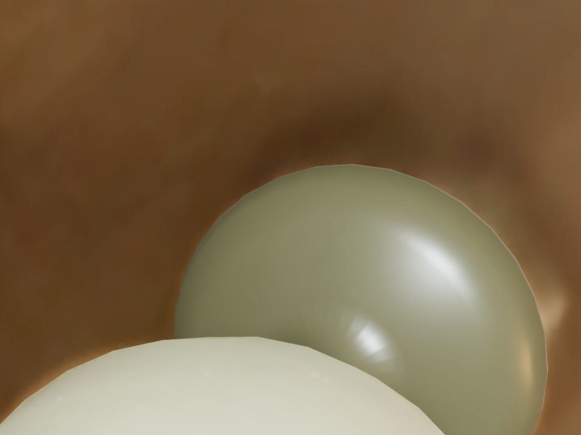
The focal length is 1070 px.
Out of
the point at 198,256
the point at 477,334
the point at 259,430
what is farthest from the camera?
the point at 198,256

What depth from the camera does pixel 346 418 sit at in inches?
7.04

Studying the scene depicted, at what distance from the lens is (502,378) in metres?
0.274

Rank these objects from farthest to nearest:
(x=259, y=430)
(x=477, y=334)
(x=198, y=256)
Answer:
(x=198, y=256), (x=477, y=334), (x=259, y=430)

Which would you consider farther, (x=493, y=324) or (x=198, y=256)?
(x=198, y=256)

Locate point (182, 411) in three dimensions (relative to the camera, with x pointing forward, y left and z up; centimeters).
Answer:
(16.7, 1.7, -3.0)

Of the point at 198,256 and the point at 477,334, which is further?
the point at 198,256

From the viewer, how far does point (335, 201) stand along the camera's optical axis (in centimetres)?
28.1

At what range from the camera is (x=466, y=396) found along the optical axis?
0.901 ft

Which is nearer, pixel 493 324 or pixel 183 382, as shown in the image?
pixel 183 382

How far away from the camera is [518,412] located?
0.911ft

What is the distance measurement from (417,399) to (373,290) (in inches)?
1.20

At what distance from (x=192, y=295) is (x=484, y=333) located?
0.082 metres

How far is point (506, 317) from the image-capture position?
0.897ft

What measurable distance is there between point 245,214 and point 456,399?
7.5cm

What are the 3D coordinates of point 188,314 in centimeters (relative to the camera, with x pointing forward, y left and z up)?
(30.1, 2.9, -2.7)

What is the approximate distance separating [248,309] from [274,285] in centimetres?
1.0

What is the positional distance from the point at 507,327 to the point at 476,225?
28 millimetres

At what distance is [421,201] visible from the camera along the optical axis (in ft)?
0.914

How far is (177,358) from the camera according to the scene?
0.609 feet

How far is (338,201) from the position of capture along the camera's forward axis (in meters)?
0.281

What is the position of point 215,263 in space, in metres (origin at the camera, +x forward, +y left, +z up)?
(0.295, 0.021, -0.013)
